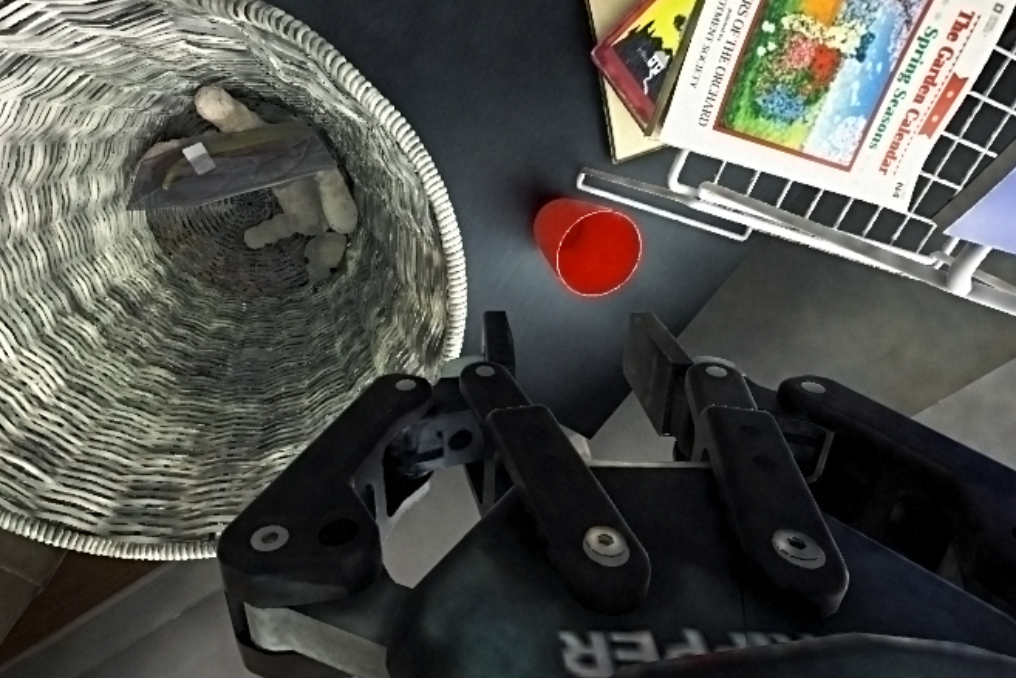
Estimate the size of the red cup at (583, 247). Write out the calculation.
Actual span ≈ 10.2 cm
Edges: (533, 231), (636, 265)
Apparent span = √((636 − 533)² + (265 − 231)²) = 108 px
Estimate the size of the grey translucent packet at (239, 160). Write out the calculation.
Actual span ≈ 15.1 cm
Edges: (131, 190), (318, 139)
Apparent span = √((318 − 131)² + (190 − 139)²) = 194 px
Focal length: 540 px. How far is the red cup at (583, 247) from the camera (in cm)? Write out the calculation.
Distance = focal length × actual span / apparent span = 540 × 10.2 / 108 = 51.0 cm
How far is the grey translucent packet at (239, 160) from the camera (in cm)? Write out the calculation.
Distance = focal length × actual span / apparent span = 540 × 15.1 / 194 = 42.0 cm
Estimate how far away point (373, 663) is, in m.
0.076
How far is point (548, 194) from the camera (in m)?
0.535
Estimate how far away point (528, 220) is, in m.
0.543
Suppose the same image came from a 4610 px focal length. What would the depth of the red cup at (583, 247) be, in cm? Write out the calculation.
Distance = focal length × actual span / apparent span = 4610 × 10.2 / 108 = 435.4 cm
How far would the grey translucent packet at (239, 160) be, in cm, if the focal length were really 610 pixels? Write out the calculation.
Distance = focal length × actual span / apparent span = 610 × 15.1 / 194 = 47.5 cm
